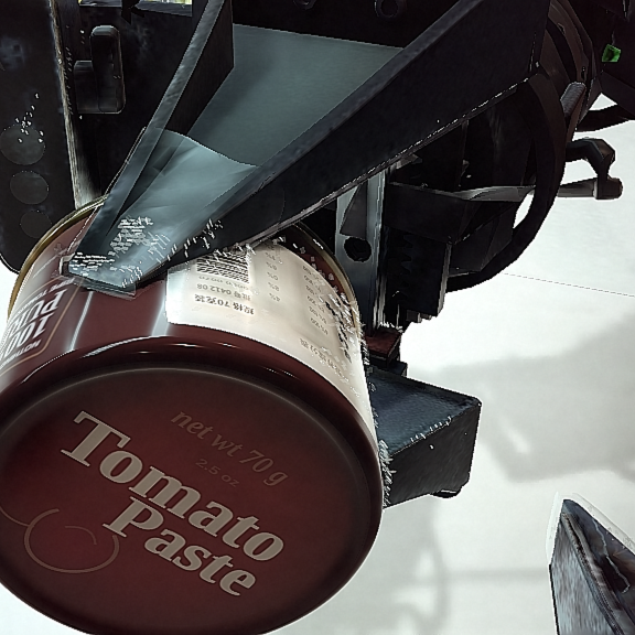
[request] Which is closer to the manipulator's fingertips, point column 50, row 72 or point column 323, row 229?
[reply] point column 323, row 229
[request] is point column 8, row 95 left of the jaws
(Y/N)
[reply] Y.
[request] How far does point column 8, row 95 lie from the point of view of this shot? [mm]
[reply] 201
